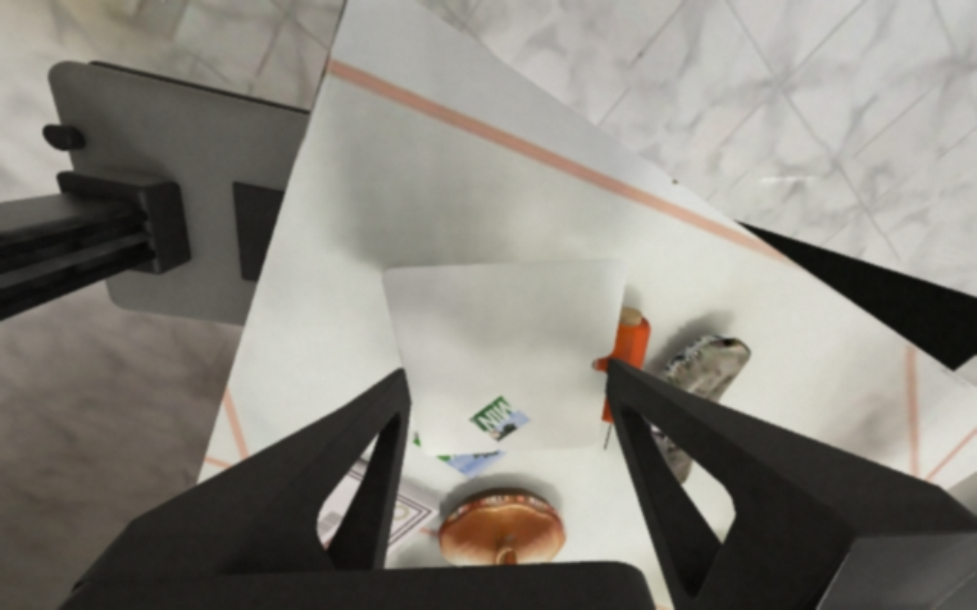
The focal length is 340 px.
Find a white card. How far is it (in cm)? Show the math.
Position in the image: (547, 308)
Endpoints: (401, 362), (612, 353)
Apparent size = √((612 - 401)² + (362 - 353)²) = 211 px
True size ≈ 7.1 cm
Depth = focal length × true size / apparent size = 340 × 7.1 / 211 = 11.4 cm
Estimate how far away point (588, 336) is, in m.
0.112
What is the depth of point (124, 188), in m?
0.557
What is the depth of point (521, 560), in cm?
21.0
